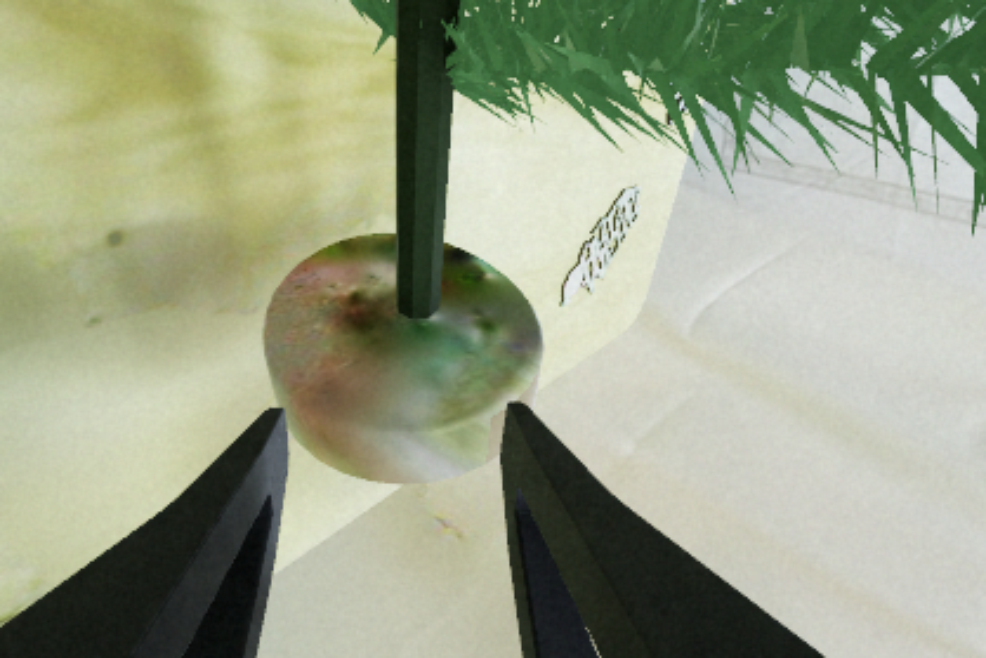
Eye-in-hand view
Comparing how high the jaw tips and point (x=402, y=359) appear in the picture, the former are lower.
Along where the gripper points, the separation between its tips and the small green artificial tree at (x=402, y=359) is 3.2 cm.
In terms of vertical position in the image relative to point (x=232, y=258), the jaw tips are further down.
